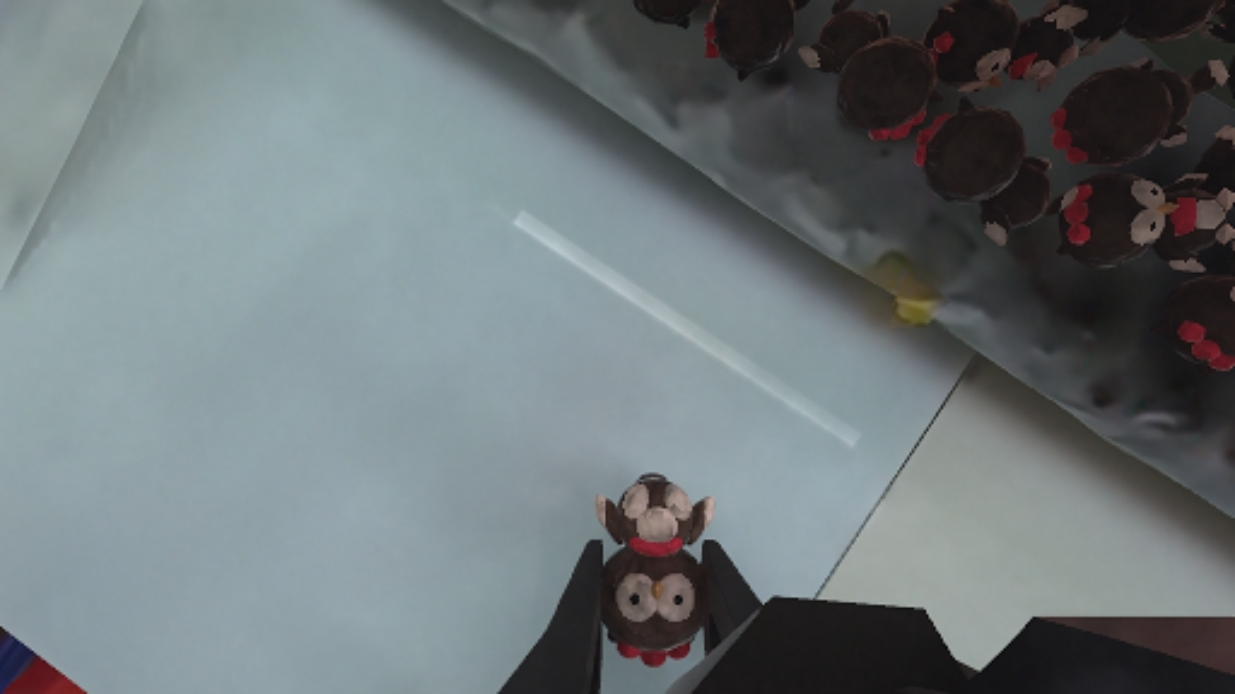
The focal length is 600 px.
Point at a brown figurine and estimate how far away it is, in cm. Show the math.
Pixel: (640, 584)
Edges: (652, 472), (664, 662)
Apparent size = √((664 - 652)² + (662 - 472)²) = 190 px
True size ≈ 3.8 cm
Distance = focal length × true size / apparent size = 600 × 3.8 / 190 = 12.0 cm
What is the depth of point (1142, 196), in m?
0.143
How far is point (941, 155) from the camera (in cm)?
14.6
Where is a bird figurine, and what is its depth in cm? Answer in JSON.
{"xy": [985, 49], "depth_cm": 14.8}
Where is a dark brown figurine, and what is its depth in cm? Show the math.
Pixel: (1156, 102)
Edges: (1124, 65), (1153, 146)
Apparent size = √((1153 - 1124)² + (146 - 65)²) = 86 px
True size ≈ 2.1 cm
Distance = focal length × true size / apparent size = 600 × 2.1 / 86 = 14.7 cm
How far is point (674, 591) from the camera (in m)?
0.118
